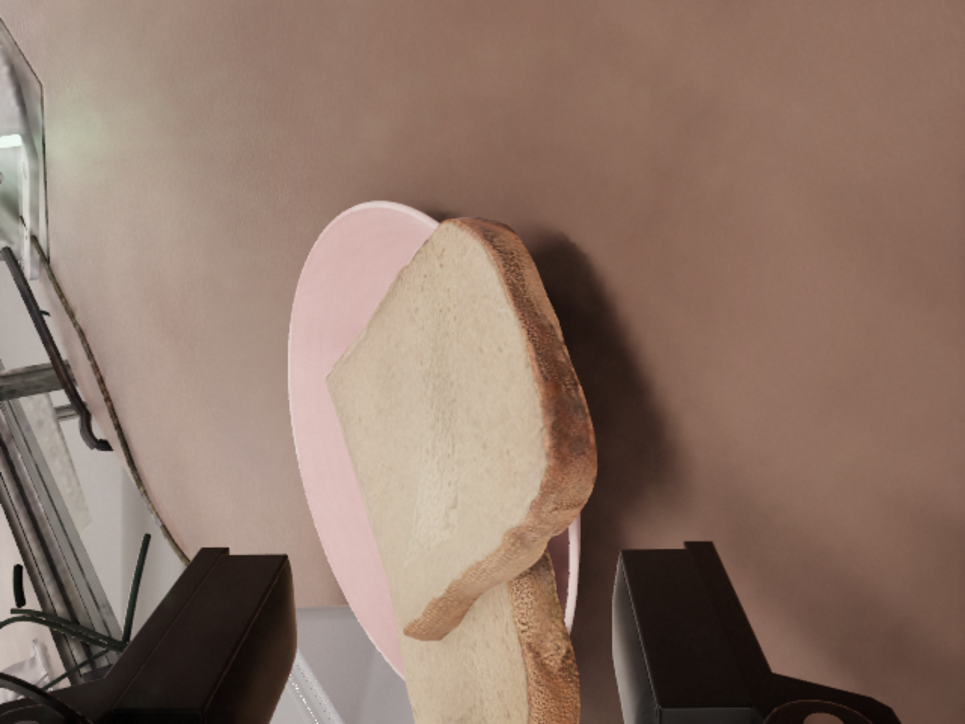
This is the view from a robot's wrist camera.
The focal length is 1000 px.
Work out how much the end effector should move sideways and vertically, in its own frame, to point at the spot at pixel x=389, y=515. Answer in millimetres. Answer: 35 millimetres to the left, 59 millimetres down
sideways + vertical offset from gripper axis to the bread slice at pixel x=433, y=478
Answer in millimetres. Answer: 17 millimetres to the left, 35 millimetres down
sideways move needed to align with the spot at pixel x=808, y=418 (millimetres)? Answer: 87 millimetres to the right
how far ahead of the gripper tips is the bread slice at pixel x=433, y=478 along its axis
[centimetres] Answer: 15.4 centimetres
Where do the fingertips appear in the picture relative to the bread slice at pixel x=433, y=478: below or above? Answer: below
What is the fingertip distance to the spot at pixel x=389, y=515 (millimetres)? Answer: 193 millimetres
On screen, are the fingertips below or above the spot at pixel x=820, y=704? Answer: above
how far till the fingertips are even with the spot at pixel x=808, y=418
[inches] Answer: 3.7 inches
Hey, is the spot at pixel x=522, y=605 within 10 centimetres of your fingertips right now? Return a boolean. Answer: false
